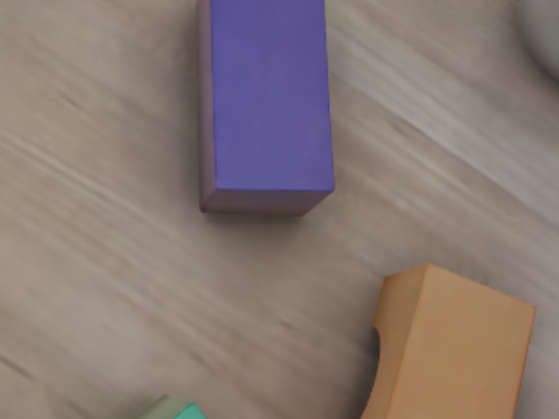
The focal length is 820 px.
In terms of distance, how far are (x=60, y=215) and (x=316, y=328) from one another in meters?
0.093

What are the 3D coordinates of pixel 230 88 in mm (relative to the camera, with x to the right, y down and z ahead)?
(-15, -37, 247)

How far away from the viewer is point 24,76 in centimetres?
27.1

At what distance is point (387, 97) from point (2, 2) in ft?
0.460

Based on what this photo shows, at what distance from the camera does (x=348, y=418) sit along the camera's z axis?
27.6cm

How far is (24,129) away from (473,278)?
0.537 feet

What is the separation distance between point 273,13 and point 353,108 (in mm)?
57

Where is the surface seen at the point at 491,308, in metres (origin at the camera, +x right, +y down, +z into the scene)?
(0.064, 0.030, 0.253)

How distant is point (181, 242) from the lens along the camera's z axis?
0.897 feet

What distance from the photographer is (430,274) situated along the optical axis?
0.821 ft

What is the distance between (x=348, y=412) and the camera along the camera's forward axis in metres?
0.276

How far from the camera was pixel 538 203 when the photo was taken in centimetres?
30.7

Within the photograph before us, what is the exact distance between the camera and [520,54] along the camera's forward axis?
318 millimetres

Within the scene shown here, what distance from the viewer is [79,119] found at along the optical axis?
0.273 metres
